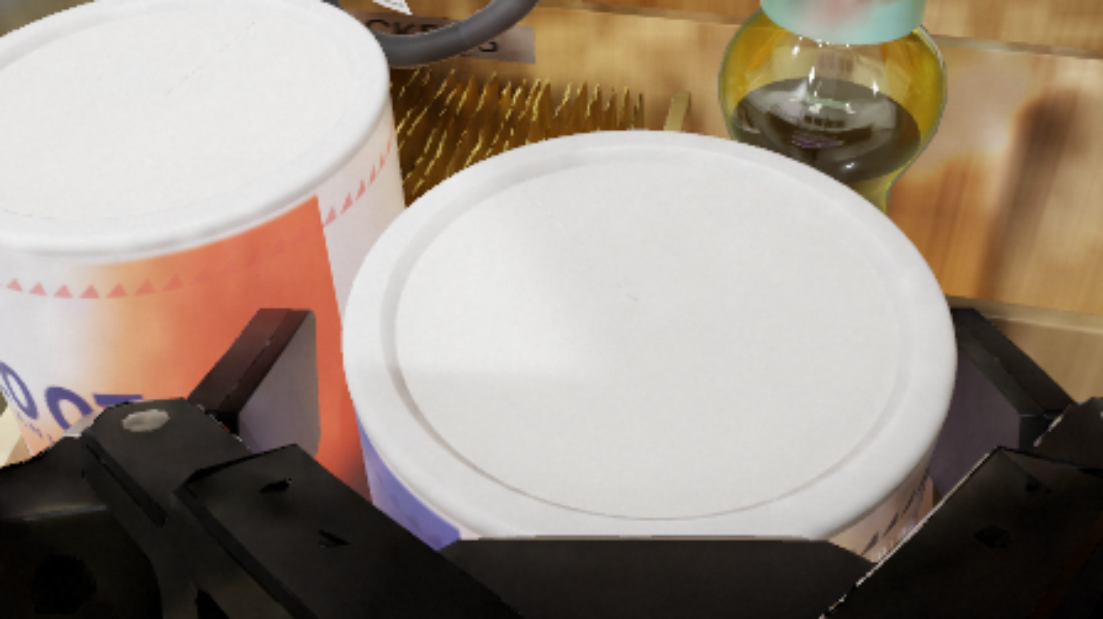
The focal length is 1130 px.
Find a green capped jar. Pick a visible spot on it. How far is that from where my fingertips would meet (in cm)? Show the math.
Where the fingertips would meet: at (613, 342), depth ≈ 17.1 cm
Green capped jar: at (815, 53), depth ≈ 24.5 cm
Ahead = object depth - fingertip depth = 24.5 - 17.1 = 7.4 cm
Right of the fingertips ≈ 4.7 cm
Down from the fingertips ≈ -5.1 cm
Straight-line distance = √(ahead² + right² + down²) = √(7.4² + 4.7² + (-5.1)²) = 10.1 cm
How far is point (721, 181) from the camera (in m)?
0.167
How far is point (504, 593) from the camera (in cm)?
8.7
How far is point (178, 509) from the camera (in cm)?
8.9
